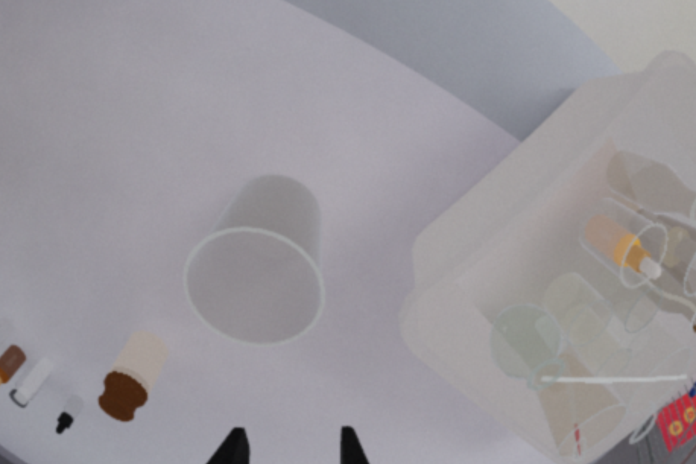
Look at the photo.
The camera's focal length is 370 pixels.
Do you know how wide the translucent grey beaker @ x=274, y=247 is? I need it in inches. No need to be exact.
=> roughly 3 inches
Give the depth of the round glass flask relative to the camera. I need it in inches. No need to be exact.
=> roughly 9 inches
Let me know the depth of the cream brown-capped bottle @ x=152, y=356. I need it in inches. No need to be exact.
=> roughly 11 inches
